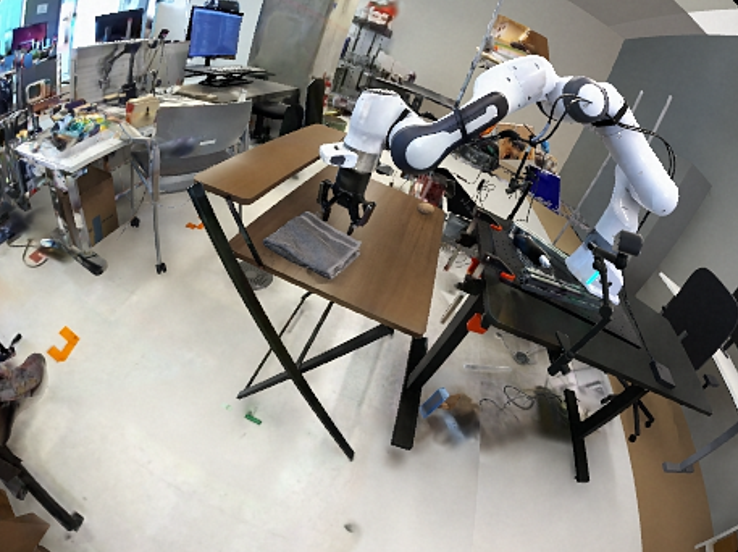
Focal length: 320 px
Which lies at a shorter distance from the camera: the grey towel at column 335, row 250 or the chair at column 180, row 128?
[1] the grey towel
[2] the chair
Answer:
[1] the grey towel
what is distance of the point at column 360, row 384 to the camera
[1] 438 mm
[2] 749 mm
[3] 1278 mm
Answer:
[3] 1278 mm
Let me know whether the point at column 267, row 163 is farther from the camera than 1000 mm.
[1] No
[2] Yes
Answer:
[1] No
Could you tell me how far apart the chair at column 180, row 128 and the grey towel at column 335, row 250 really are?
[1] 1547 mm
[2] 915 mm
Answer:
[2] 915 mm
